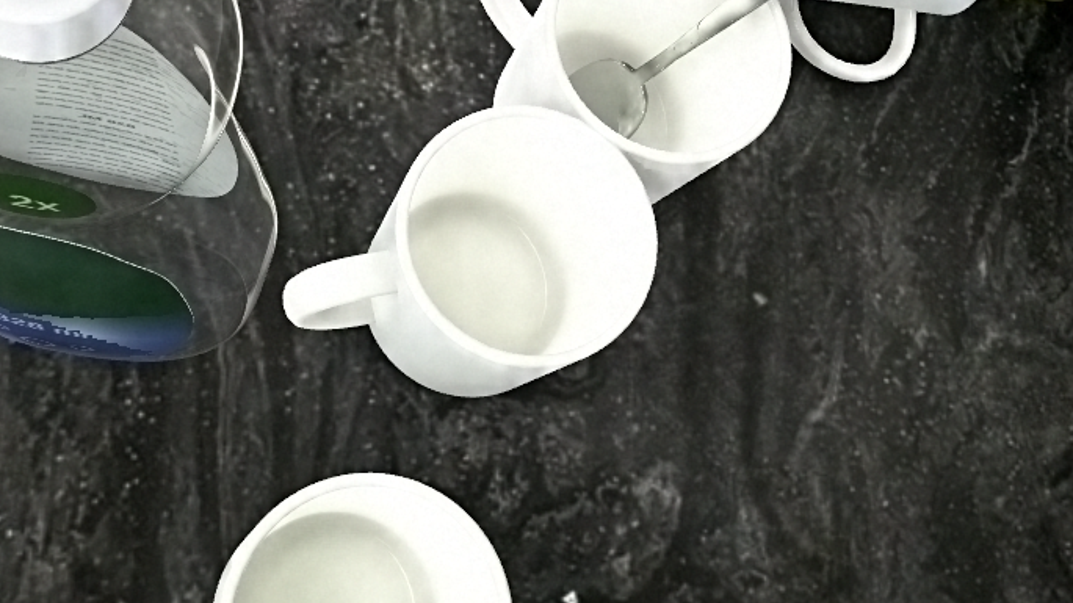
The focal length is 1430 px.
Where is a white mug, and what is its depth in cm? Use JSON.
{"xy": [525, 212], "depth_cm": 49.1}
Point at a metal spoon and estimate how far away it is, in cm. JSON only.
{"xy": [610, 101], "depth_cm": 49.1}
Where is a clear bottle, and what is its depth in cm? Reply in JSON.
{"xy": [24, 210], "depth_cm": 26.9}
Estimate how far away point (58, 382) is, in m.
0.46
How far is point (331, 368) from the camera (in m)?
0.48
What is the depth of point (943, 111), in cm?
55.4
